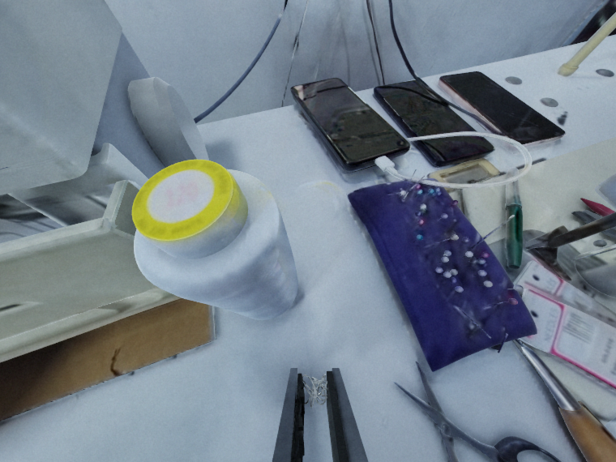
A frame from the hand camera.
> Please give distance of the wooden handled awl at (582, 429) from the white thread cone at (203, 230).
Roughly 8.4 inches.
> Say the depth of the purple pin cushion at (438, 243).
The purple pin cushion at (438, 243) sits about 5.0 inches away.
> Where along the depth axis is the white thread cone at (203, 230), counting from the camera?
I'd estimate 1.7 inches.
